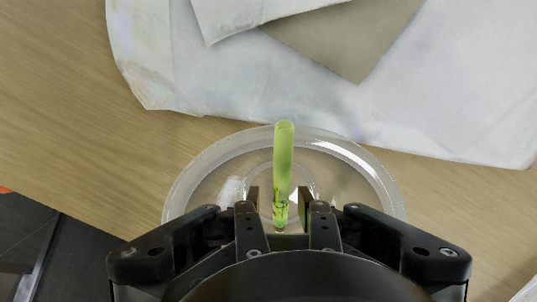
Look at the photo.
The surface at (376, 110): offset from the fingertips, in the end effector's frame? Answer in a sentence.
It's 3.0in to the right, 2.7in up and 0.3in forward in the gripper's frame.
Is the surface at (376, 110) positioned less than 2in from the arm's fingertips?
no
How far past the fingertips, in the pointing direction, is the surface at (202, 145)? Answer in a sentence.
Measured along the approach axis, the fingertips are short of the surface at (202, 145) by 1.8in.
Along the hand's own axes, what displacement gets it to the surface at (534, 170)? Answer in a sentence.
In gripper coordinates, the offset from the fingertips to the surface at (534, 170) is 10.1in to the right, 0.5in up and 1.9in forward.
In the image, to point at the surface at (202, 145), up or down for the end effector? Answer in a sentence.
To point right at the surface at (202, 145), the image-frame shift for the gripper is up.
